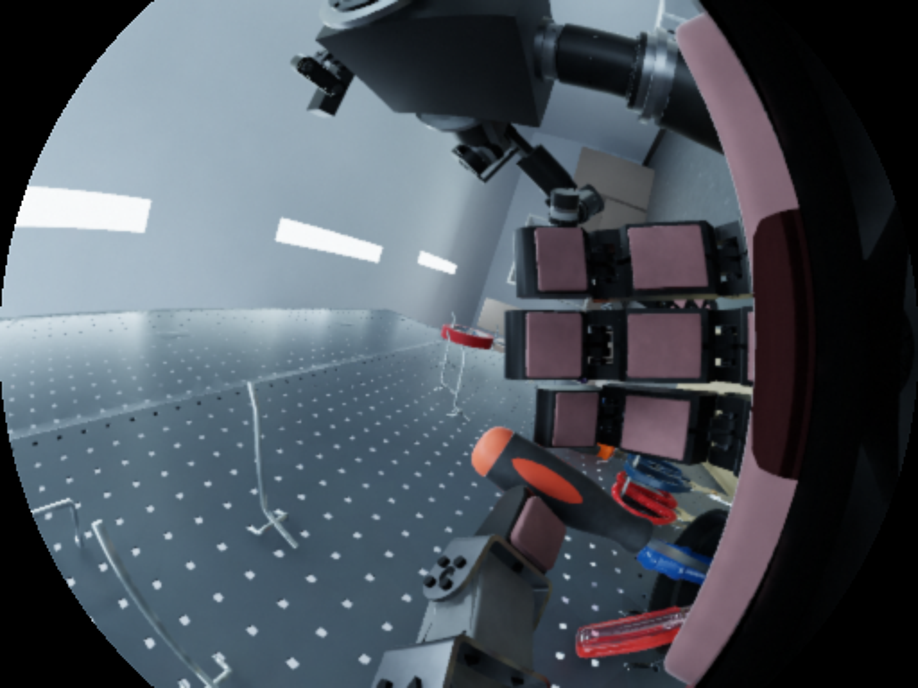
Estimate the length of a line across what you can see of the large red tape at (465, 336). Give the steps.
Real size ≈ 10.3 cm
Opposite edges: (442, 329), (492, 344)
Apparent size = sqrt((492 - 442)^2 + (344 - 329)^2) = 52 px
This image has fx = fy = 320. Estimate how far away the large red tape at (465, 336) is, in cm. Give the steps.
Depth = focal length * real size / apparent size = 320 * 10.3 / 52 = 63.4 cm
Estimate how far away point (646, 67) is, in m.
0.257
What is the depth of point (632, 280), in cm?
10.4
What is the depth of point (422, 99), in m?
0.503
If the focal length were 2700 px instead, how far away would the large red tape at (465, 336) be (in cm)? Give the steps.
Depth = focal length * real size / apparent size = 2700 * 10.3 / 52 = 534.8 cm
